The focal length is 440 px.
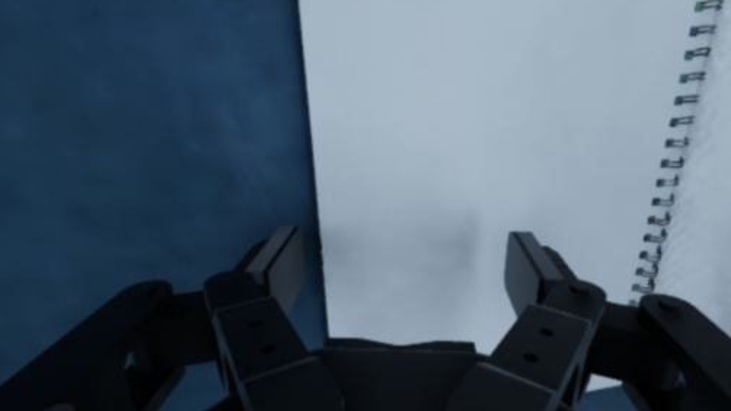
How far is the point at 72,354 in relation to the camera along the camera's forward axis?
8.6 centimetres

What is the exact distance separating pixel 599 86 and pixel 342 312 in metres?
0.129

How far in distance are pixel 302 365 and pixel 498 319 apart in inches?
5.37

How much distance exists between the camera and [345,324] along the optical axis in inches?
6.76

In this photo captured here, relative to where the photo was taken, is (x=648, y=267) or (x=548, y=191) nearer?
(x=548, y=191)

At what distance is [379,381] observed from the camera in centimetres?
7.7

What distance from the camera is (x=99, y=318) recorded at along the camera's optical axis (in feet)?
0.321

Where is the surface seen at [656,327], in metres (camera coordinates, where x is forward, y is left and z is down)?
(0.091, -0.064, 0.027)

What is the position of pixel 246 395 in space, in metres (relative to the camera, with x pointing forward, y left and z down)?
(0.065, 0.017, 0.028)

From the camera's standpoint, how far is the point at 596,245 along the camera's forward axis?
0.594 ft

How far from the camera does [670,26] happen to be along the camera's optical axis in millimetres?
154

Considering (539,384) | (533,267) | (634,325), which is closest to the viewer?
(539,384)

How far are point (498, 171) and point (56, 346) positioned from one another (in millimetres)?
140

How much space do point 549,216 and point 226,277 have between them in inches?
4.98

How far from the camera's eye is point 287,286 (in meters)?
0.138

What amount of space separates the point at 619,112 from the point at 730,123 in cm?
6.1

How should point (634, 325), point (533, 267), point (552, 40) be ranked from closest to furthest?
point (634, 325) < point (533, 267) < point (552, 40)

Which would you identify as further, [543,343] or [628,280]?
[628,280]

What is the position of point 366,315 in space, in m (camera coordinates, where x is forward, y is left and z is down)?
(0.172, -0.001, 0.044)

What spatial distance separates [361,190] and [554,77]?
80 millimetres

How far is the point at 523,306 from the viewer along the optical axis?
126mm

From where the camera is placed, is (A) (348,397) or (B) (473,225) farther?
(B) (473,225)

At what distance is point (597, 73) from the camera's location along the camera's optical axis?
15.6 centimetres
